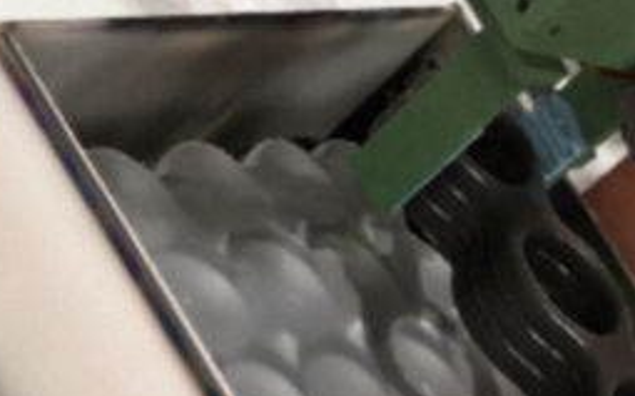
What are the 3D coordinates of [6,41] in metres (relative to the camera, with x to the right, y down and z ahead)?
(-0.092, -0.046, 0.714)

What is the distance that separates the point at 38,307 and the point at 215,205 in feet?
0.323

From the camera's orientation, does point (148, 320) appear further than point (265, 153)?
No

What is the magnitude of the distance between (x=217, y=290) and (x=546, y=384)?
0.112 m

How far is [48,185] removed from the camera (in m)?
0.707

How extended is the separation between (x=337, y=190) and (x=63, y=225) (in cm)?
16.8

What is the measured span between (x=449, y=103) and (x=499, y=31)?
0.043 metres

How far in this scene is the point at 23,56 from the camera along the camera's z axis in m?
0.716

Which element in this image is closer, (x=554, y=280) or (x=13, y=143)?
(x=13, y=143)

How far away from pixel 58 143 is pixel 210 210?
0.321 ft

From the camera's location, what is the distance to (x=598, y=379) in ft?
2.506

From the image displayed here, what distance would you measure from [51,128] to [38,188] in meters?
0.018

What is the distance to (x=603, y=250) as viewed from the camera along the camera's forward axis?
898mm

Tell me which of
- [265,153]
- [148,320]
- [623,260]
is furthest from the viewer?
[623,260]

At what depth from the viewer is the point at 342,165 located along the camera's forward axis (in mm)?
866

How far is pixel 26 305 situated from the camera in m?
0.716

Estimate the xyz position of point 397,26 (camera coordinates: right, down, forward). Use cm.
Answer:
(3.0, -6.4, 90.2)

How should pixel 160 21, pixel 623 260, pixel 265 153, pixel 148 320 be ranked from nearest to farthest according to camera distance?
pixel 148 320 < pixel 160 21 < pixel 265 153 < pixel 623 260

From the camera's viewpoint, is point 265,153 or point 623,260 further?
point 623,260

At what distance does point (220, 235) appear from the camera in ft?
2.577

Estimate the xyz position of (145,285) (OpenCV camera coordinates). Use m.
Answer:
(-0.049, 0.025, 0.689)

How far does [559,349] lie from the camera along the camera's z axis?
774 mm

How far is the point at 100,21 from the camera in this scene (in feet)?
2.475
